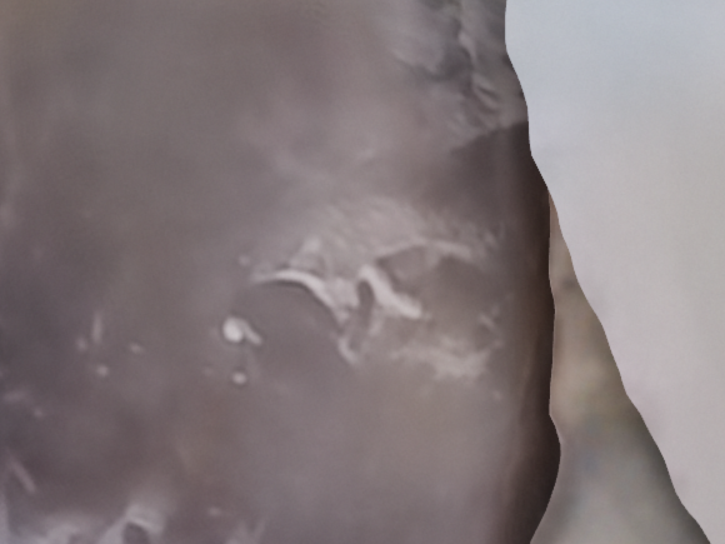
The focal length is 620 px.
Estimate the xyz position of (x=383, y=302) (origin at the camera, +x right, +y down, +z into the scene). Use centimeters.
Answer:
(0.8, 1.2, 24.7)

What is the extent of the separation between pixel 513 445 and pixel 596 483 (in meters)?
0.051

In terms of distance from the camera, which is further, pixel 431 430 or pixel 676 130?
pixel 431 430

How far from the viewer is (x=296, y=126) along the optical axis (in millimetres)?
244

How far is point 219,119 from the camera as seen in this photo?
234mm

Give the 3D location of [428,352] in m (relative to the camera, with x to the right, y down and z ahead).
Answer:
(0.027, 0.033, 0.251)

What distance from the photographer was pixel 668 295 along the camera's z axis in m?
0.198

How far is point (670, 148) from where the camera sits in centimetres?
21.1

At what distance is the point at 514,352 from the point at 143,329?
0.505ft

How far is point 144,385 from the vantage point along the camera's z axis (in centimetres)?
21.4

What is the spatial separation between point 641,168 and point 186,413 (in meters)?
0.188

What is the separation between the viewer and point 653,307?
0.198m

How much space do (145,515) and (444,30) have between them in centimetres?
24.2

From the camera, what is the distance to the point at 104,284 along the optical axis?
21.3cm

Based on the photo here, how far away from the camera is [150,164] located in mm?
224

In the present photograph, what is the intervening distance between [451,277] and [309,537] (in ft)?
0.395

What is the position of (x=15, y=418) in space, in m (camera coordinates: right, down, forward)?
(-0.125, 0.053, 0.197)

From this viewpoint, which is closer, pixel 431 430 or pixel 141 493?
pixel 141 493

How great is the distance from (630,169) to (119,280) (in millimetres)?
189

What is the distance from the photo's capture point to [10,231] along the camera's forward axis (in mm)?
204
